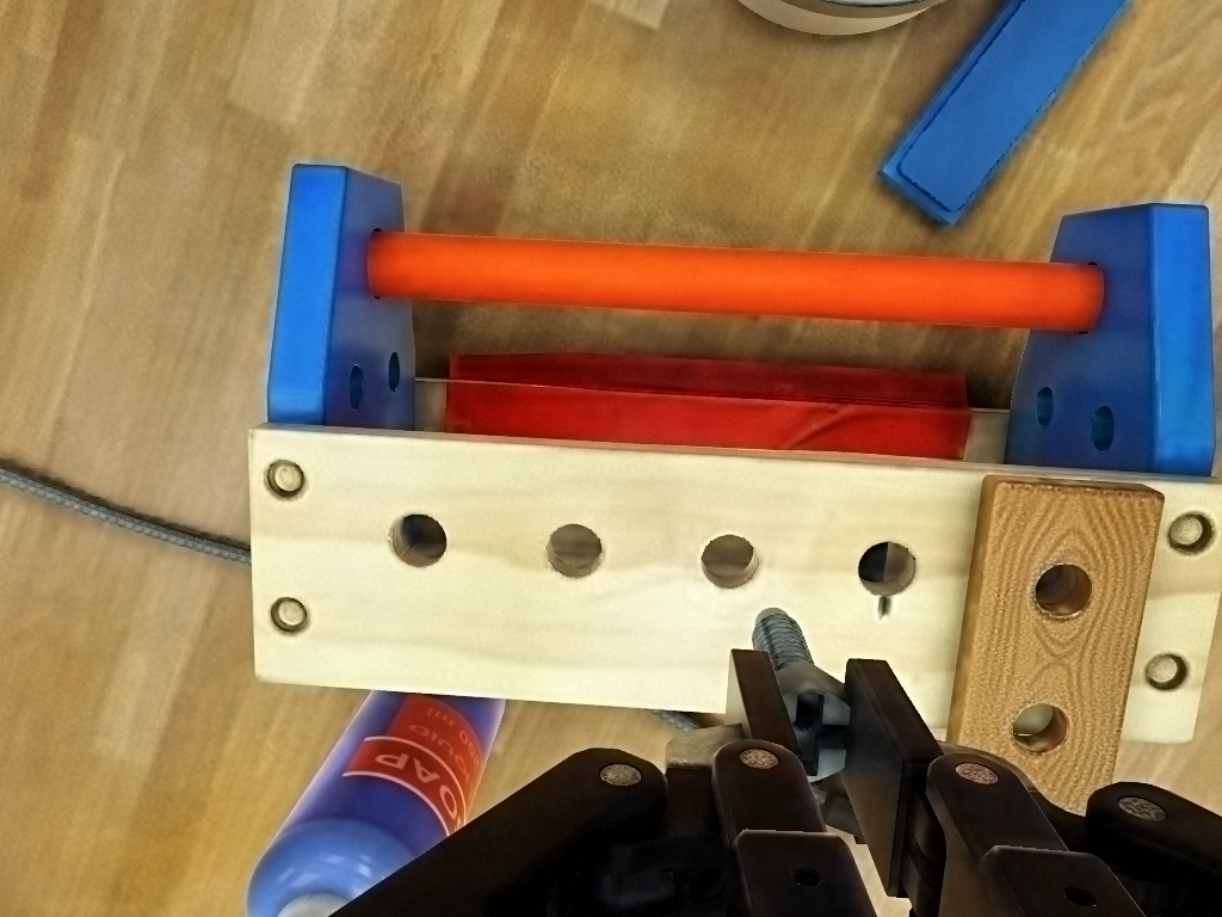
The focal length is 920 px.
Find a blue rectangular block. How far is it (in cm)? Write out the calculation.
Location: (985, 104)
Endpoints: (964, 56), (1039, 115)
Span in the image = √((1039 − 964)² + (115 − 56)²) = 95 px
Real span ≈ 3.3 cm
Depth = focal length × real span / span in the image = 920 × 3.3 / 95 = 32.0 cm
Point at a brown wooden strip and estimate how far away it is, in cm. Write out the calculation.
Location: (1028, 665)
Endpoints: (962, 622), (1135, 654)
Span in the image = √((1135 − 962)² + (654 − 622)²) = 176 px
Real span ≈ 4.1 cm
Depth = focal length × real span / span in the image = 920 × 4.1 / 176 = 21.4 cm
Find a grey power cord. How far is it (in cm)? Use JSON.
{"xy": [166, 535], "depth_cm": 36.5}
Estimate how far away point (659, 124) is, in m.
0.330
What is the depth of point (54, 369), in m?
0.360
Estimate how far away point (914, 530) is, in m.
0.232
